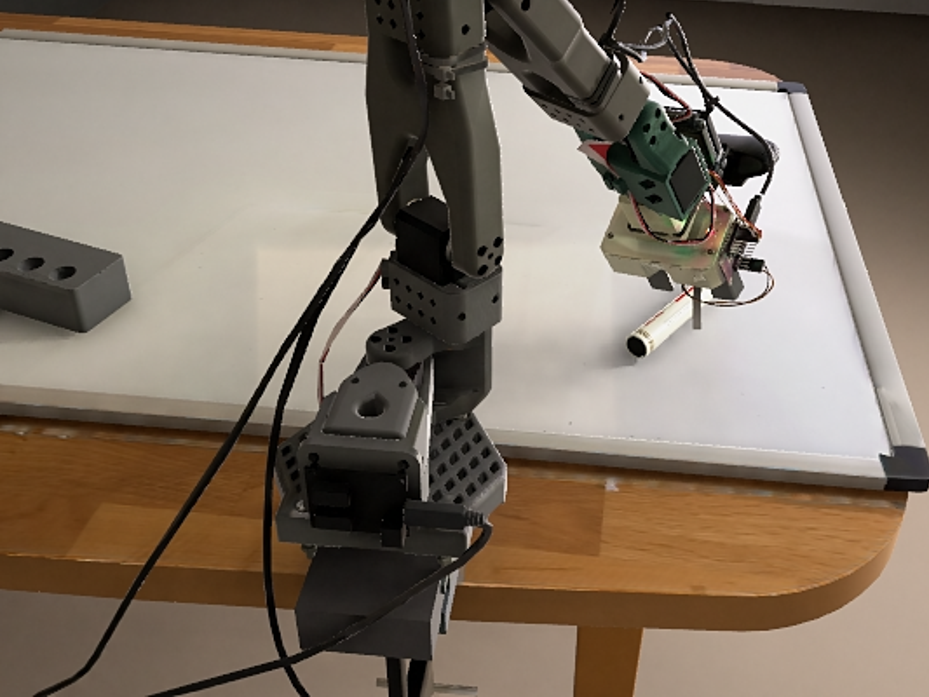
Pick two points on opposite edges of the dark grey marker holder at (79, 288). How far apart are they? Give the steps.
Real size ≈ 6.0 cm
Edge pixels: (48, 324), (71, 240)
Size in the image = √((71 − 48)² + (324 − 240)²) = 87 px
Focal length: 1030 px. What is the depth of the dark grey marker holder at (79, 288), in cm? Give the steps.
Distance from the camera = focal length × real size / size in the image = 1030 × 6.0 / 87 = 71.0 cm
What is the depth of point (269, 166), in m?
0.874
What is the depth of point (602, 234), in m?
0.801
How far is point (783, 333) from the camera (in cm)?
69.9
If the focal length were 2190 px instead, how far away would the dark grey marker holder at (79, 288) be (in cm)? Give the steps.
Distance from the camera = focal length × real size / size in the image = 2190 × 6.0 / 87 = 151.0 cm
